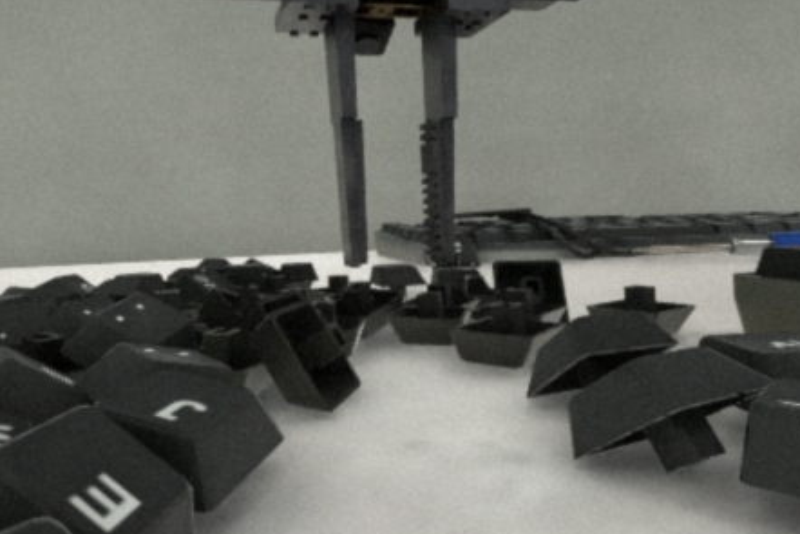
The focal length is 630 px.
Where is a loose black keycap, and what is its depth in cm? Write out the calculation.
Location: (295, 361)
Opposite edges: (279, 309), (338, 407)
Size in the image = sqrt((338 - 279)^2 + (407 - 309)^2) = 114 px
True size ≈ 1.8 cm
Depth = focal length * true size / size in the image = 630 * 1.8 / 114 = 9.9 cm
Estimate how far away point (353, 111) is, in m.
0.233
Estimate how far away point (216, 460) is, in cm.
6.4
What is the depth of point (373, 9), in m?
0.256
